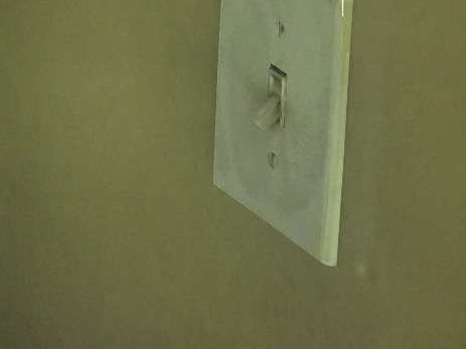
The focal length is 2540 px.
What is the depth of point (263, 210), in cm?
106.8
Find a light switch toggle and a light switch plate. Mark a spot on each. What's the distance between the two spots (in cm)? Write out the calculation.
Light switch toggle: pixel (269, 111), depth ≈ 103.7 cm
Light switch plate: pixel (285, 160), depth ≈ 104.7 cm
Difference in the image plane ≈ 2.1 cm
Depth difference = 104.7 − 103.7 = 1.0 cm
Distance = √(difference in the image plane² + depth difference²) = √(2.1² + 1.0²) = 2.3 cm
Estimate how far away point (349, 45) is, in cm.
99.6
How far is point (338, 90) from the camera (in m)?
1.00
